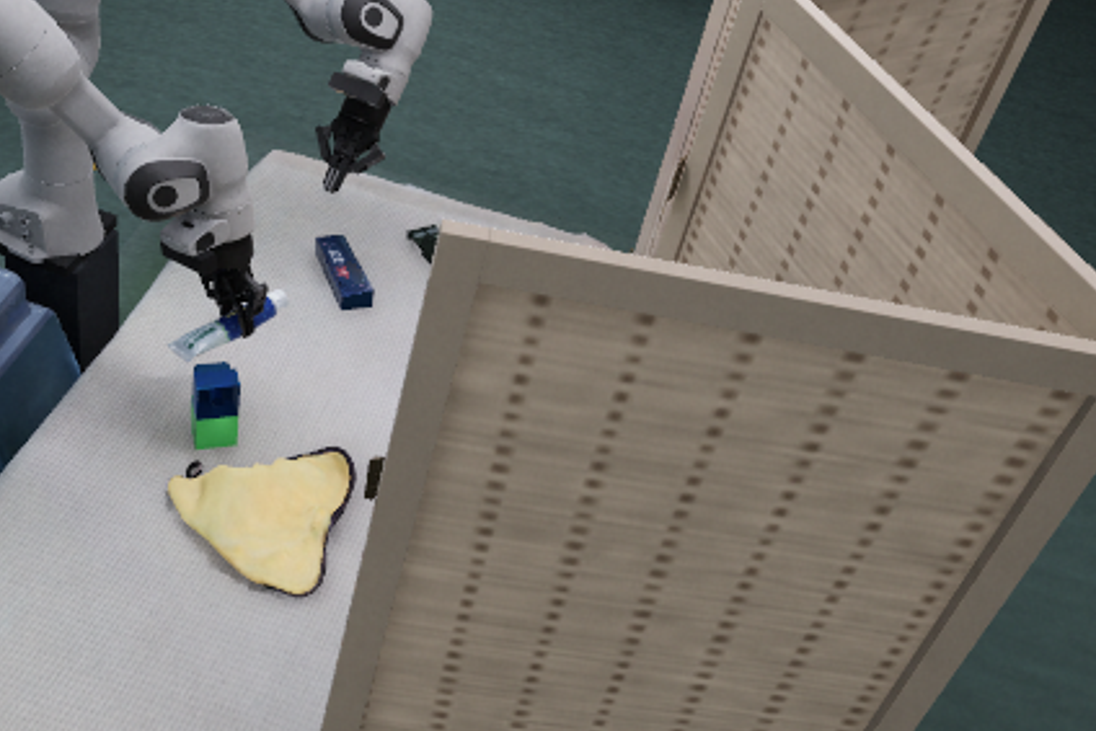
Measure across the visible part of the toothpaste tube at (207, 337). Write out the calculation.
True size ≈ 10.3 cm
Edge pixels: (173, 353), (239, 323)
Size in pixels = √((239 - 173)² + (353 - 323)²) = 72 px
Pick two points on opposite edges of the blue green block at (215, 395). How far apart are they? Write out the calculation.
True size ≈ 8.5 cm
Edge pixels: (215, 362), (215, 418)
Size in pixels = 418 - 362 = 56 px
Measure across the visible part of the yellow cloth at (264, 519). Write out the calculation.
True size ≈ 17.5 cm
Edge pixels: (259, 465), (271, 588)
Size in pixels = √((271 - 259)² + (588 - 465)²) = 124 px
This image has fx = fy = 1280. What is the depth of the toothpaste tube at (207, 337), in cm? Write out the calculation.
Depth = focal length × true size / size in pixels = 1280 × 10.3 / 72 = 183.1 cm
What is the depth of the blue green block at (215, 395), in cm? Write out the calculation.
Depth = focal length × true size / size in pixels = 1280 × 8.5 / 56 = 194.3 cm
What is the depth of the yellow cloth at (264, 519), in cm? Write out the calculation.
Depth = focal length × true size / size in pixels = 1280 × 17.5 / 124 = 180.6 cm
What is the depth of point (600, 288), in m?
0.790
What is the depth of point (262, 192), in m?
2.435
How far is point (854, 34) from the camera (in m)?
1.319
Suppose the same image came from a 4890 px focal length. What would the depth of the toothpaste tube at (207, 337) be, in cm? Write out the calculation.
Depth = focal length × true size / size in pixels = 4890 × 10.3 / 72 = 699.5 cm
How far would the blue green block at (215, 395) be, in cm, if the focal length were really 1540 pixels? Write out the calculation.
Depth = focal length × true size / size in pixels = 1540 × 8.5 / 56 = 233.8 cm
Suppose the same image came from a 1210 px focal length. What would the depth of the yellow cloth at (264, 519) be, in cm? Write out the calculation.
Depth = focal length × true size / size in pixels = 1210 × 17.5 / 124 = 170.8 cm
